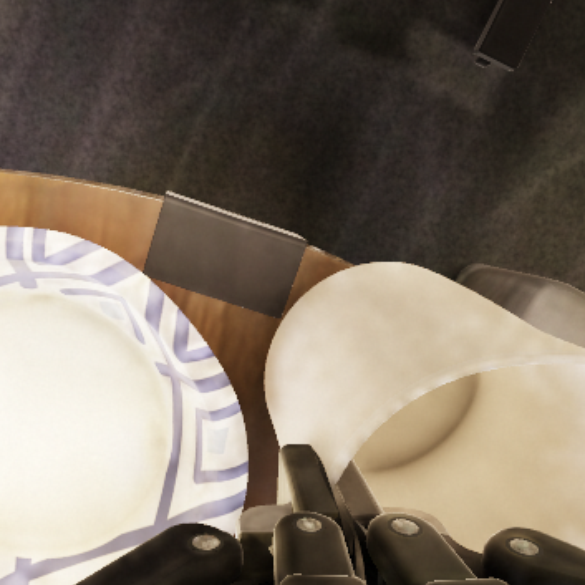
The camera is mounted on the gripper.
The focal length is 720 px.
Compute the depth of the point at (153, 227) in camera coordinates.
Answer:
24.4 cm
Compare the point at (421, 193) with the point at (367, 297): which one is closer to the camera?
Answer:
The point at (367, 297)
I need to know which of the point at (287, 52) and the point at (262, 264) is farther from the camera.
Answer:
The point at (287, 52)
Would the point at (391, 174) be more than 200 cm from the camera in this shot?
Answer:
No
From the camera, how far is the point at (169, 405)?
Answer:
24.8 cm
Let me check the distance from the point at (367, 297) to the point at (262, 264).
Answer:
5.8 cm
